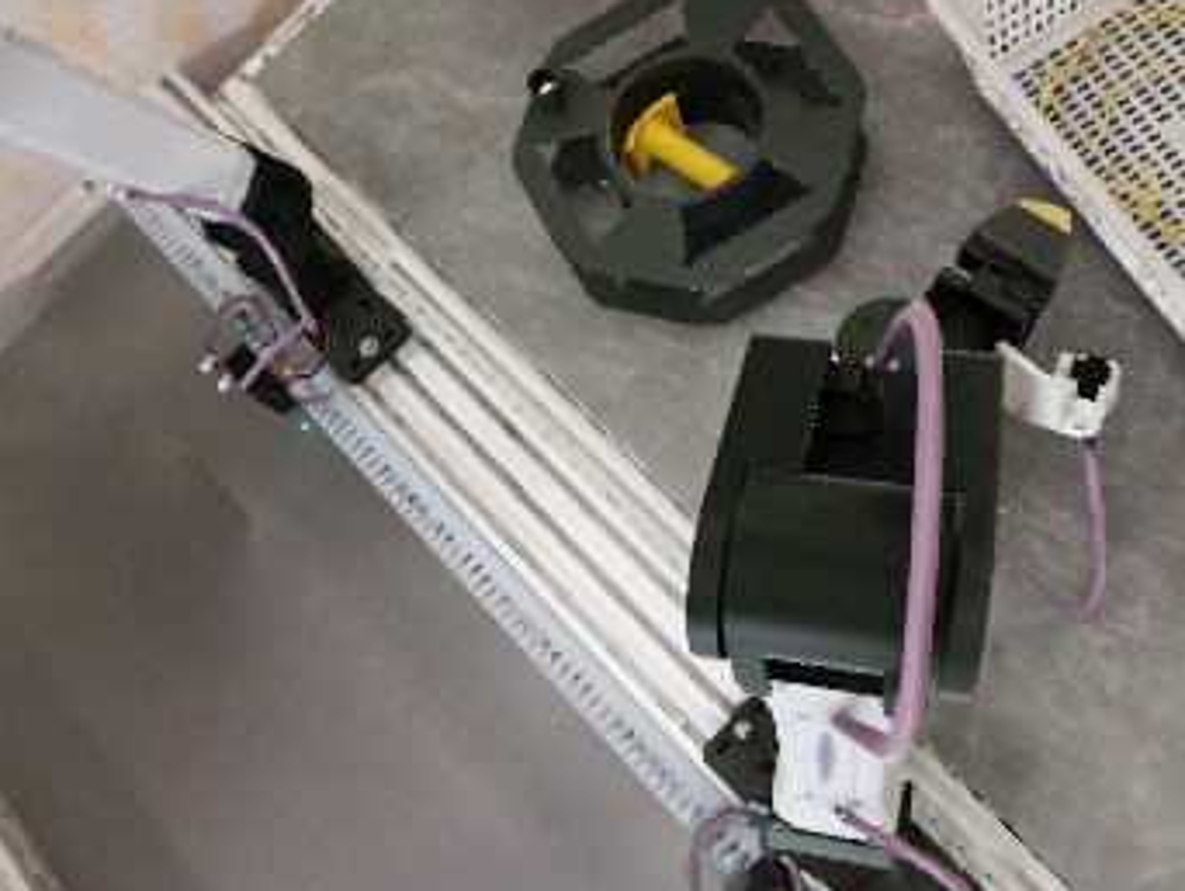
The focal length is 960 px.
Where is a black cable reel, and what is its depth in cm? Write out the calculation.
Pixel: (653, 247)
Endpoints: (551, 237), (848, 59)
Apparent size = √((848 − 551)² + (237 − 59)²) = 346 px
Actual size ≈ 25.7 cm
Distance from the camera = focal length × actual size ÷ apparent size = 960 × 25.7 ÷ 346 = 71.3 cm
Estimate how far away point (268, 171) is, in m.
0.68
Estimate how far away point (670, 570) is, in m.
0.72
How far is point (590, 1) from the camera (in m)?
0.86
